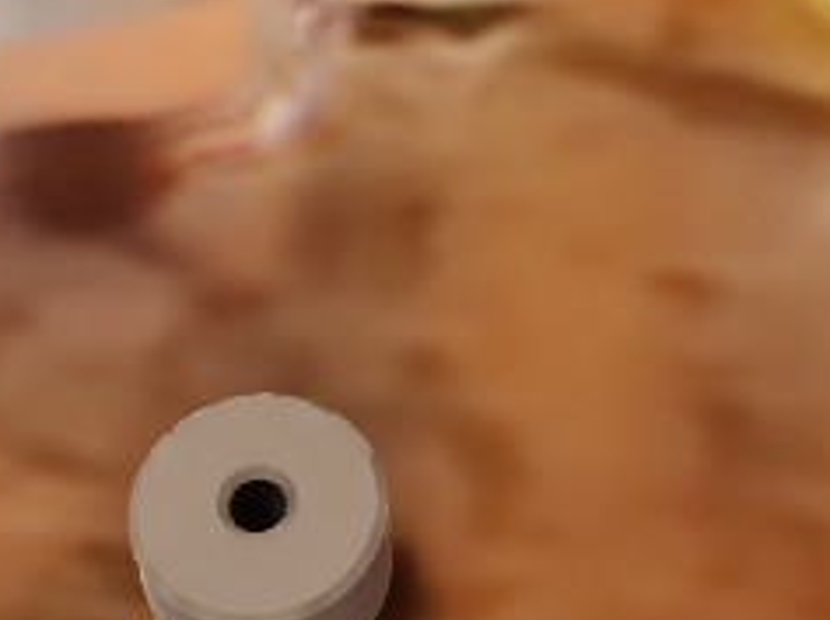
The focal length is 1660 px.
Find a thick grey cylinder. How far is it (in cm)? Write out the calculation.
Location: (232, 495)
Edges: (133, 548), (388, 528)
Size in pixels = √((388 − 133)² + (548 − 528)²) = 256 px
Physical size ≈ 1.7 cm
Depth = focal length × physical size / size in pixels = 1660 × 1.7 / 256 = 11.0 cm
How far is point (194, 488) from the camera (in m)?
0.112
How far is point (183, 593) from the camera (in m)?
0.107
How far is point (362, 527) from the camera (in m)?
0.109
